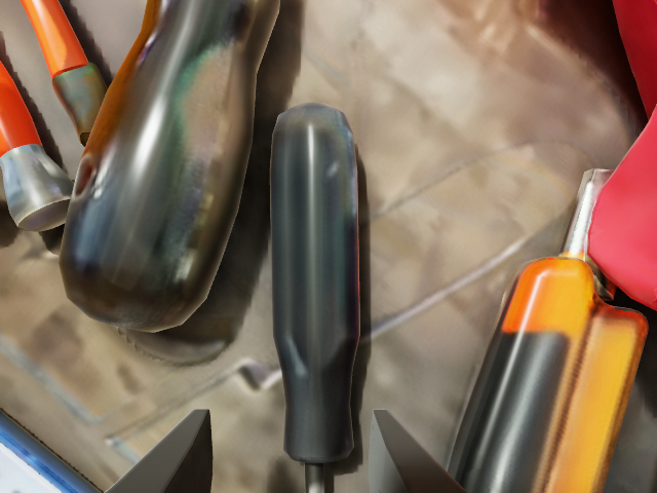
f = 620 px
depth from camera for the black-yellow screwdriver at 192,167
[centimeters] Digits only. 12.4
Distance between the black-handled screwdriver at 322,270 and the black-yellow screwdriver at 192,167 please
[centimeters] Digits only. 3.5
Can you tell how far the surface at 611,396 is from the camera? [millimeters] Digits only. 136
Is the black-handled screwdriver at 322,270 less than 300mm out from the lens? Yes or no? yes
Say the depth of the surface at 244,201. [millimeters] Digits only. 155
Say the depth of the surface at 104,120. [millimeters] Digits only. 126
